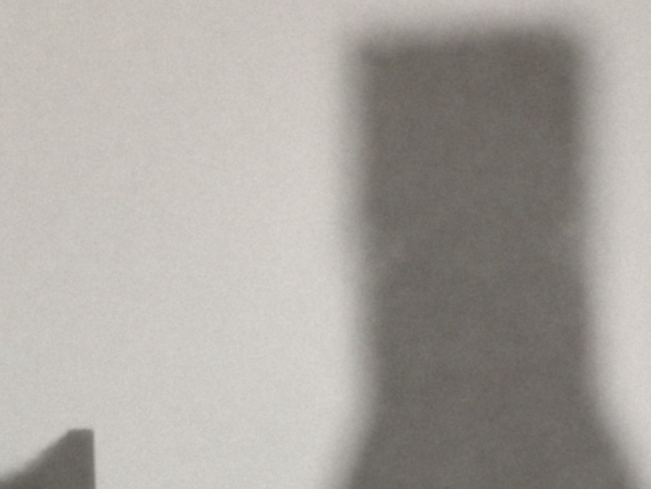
Question: Determine whether the spot at pixel (81,203) is located at a distance greater than 3.7 inches from the camera. (Y/N)
Answer: Y

Question: How much distance separates the camera from the spot at pixel (264,469)?
Answer: In this image, the depth of the spot at pixel (264,469) is roughly 5.2 inches.

Question: How far are the spot at pixel (115,32) and the spot at pixel (288,265) from each other?
Answer: The spot at pixel (115,32) and the spot at pixel (288,265) sit about 1.3 inches from each other.

Question: Estimate the real-world distance between the spot at pixel (165,93) and the spot at pixel (81,203).
Answer: The distance separating the spot at pixel (165,93) and the spot at pixel (81,203) is roughly 0.6 inches.

Question: How much distance separates the camera from the spot at pixel (115,32)?
Answer: The camera is separated from the spot at pixel (115,32) by 5.4 inches.

